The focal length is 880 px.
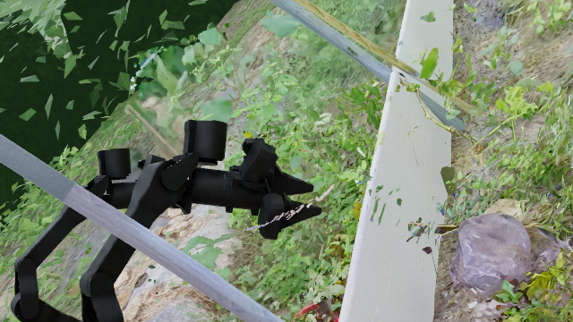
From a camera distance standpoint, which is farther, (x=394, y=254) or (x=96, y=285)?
(x=394, y=254)

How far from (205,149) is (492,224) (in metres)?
0.50

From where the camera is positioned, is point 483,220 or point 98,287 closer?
point 98,287

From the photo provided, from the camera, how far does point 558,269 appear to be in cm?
131.5

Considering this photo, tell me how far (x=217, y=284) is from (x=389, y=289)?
1.179 feet

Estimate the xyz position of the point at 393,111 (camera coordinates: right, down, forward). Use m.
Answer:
(0.230, -0.107, 1.894)

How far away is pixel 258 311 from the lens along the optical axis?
119.6 centimetres

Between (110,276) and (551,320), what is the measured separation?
0.64 meters

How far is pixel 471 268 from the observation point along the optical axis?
1.43m

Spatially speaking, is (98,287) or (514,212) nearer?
(98,287)

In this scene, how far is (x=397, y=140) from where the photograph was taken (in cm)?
181.6

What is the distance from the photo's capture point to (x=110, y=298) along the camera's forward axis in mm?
1257

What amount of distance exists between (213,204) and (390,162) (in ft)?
1.59

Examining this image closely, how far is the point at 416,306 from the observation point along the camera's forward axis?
4.821 ft

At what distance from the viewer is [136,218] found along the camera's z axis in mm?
1295

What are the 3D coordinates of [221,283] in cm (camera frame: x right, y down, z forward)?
(-8.8, 16.6, 118.9)

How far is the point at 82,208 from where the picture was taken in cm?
116.0
